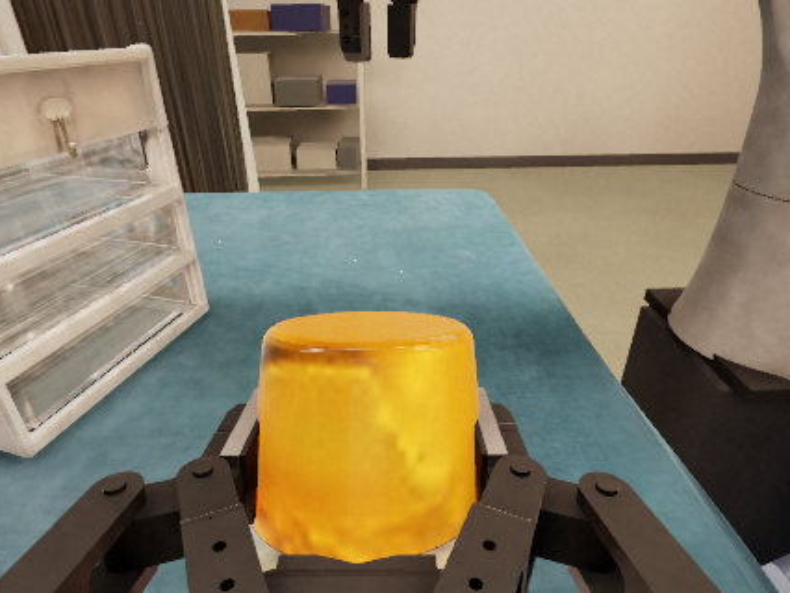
The white drawer organizer at [43, 141] lies to the gripper's left.
Along the tool axis, the white drawer organizer at [43, 141] sits beyond the tool tip by 21 cm.
